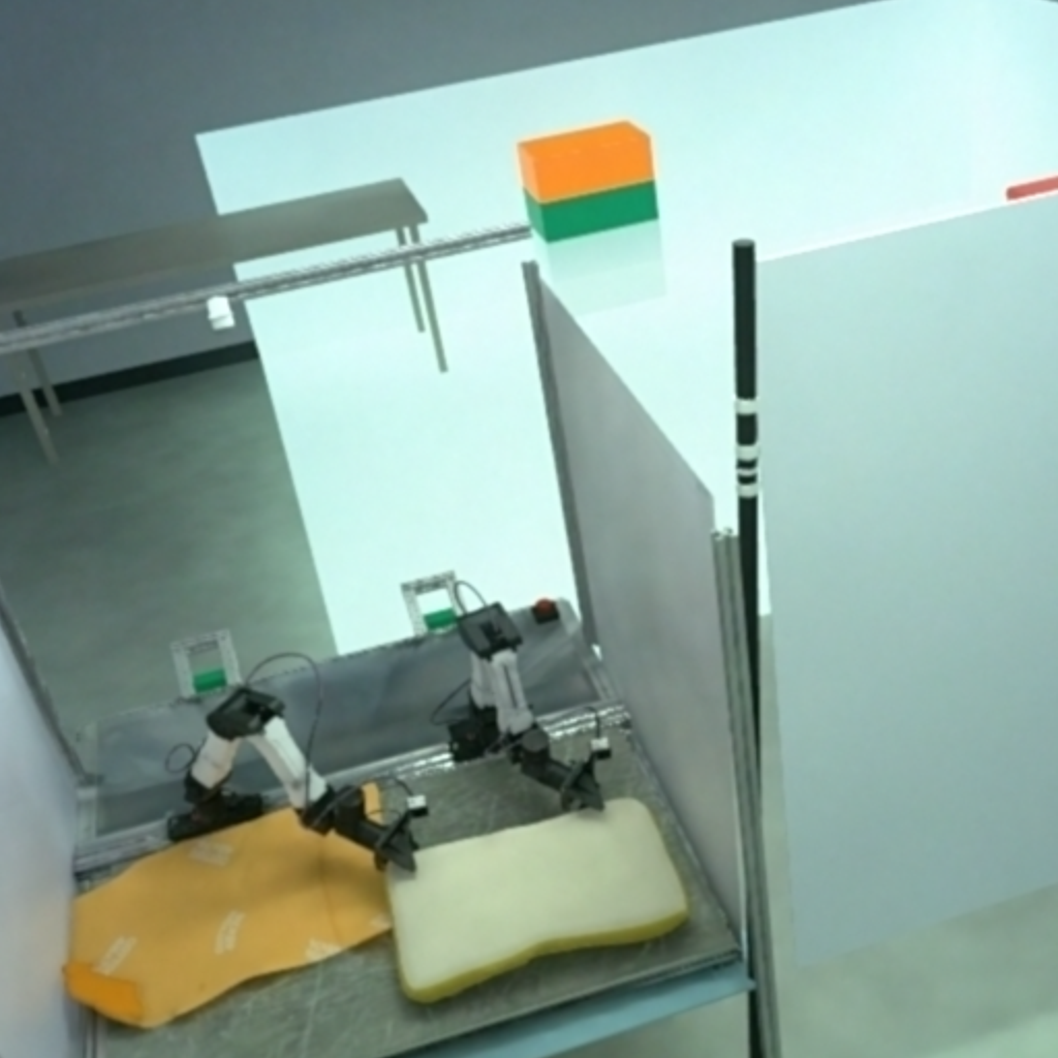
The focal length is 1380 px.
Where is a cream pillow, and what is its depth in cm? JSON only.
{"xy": [623, 868], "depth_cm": 251.4}
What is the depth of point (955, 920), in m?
3.48
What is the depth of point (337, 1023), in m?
2.43
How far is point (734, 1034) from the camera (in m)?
3.27
